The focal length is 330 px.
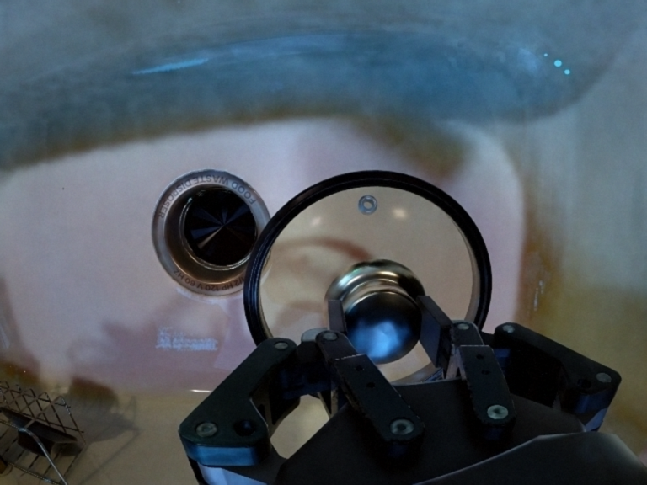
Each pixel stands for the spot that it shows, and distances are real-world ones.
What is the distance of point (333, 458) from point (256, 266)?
0.438ft

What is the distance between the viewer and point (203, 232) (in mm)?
329

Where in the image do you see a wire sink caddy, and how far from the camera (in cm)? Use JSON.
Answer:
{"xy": [6, 423], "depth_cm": 14.7}

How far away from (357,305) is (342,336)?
34 mm

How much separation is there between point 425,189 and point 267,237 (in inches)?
3.63

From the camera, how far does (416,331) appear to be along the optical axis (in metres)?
0.156

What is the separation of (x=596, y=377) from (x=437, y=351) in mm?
70

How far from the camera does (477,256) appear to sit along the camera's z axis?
185 millimetres

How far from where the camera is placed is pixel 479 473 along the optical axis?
3.4 cm

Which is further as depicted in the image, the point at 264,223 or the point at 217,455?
the point at 264,223

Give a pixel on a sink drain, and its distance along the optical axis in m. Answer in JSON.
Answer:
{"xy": [230, 221], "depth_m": 0.330}

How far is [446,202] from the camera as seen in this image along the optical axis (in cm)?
17.8

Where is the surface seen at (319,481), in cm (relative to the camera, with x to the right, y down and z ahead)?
(-0.1, 5.2, 5.9)

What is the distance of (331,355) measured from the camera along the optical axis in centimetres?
10.8

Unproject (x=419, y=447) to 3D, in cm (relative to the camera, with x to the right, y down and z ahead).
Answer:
(2.2, 4.7, 6.4)

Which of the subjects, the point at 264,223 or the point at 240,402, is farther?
the point at 264,223

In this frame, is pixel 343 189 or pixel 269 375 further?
pixel 343 189

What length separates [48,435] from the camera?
0.176m

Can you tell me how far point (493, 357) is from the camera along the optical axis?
0.092m
